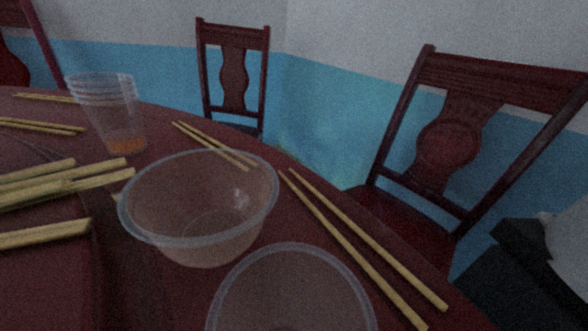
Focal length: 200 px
1. Can the hand, opened 8 in, get around the clear tub @ (195, 231)?
Yes.
2. How far into the scene is the dark red chair @ (224, 34), counting from the camera, in inches?
42.0
3. Guess how far the chopstick @ (439, 305) is from the lens. Measure in inches.
6.5
